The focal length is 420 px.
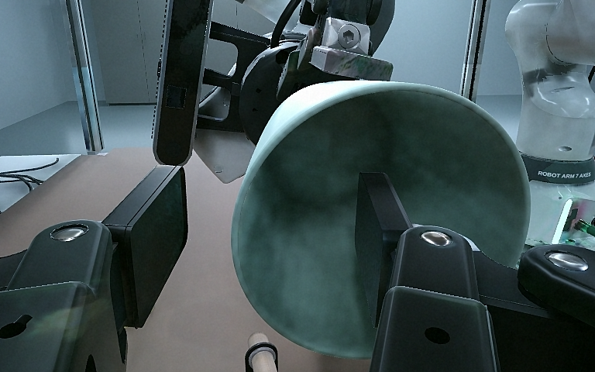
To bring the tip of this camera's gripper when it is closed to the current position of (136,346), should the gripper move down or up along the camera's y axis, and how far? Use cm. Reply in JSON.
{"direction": "down", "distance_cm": 18.7}

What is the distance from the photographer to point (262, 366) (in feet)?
0.797

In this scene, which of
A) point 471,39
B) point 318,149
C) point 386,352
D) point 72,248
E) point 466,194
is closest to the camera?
point 386,352

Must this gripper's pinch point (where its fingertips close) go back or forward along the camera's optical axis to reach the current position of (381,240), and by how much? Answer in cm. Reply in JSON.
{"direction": "back", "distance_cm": 3.8}

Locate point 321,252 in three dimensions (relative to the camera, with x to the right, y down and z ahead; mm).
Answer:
(9, 25, 161)

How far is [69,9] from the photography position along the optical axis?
1118 millimetres

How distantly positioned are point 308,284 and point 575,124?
25.28 inches

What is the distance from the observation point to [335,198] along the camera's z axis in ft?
0.624

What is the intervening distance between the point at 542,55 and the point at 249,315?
1.898 feet

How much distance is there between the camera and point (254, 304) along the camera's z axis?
10.9 centimetres

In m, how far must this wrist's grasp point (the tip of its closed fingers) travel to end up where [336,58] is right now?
0.053

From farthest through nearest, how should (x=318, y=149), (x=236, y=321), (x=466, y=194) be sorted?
(x=236, y=321) > (x=318, y=149) > (x=466, y=194)

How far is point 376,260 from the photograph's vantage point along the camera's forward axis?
0.281 ft

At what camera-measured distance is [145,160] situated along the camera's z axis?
1.209 m

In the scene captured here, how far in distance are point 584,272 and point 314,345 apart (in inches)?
2.89

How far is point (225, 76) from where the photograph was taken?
294mm

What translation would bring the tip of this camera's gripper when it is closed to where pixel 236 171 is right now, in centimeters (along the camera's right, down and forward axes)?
(-4.2, -1.7, 21.7)

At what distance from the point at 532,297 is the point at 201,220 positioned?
80.8 centimetres

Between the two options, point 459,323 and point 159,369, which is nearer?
point 459,323

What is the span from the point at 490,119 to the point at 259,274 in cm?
7.2

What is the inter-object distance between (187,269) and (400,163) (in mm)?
560

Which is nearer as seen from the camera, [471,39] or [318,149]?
[318,149]

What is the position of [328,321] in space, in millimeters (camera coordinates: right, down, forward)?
(9, 41, 128)

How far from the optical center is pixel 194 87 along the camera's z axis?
270mm

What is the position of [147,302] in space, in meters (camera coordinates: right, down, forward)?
(-0.032, 0.025, 0.091)

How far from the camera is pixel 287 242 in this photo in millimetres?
154

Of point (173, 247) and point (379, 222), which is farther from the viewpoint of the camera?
point (173, 247)
